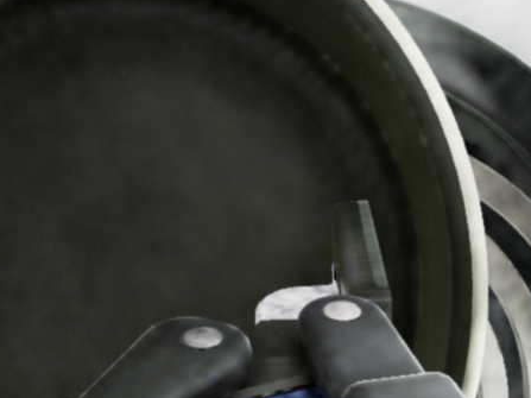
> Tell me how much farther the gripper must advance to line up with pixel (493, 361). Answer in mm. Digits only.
60
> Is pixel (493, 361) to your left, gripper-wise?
no
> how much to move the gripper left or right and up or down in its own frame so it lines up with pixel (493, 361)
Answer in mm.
right by 23, then down by 60
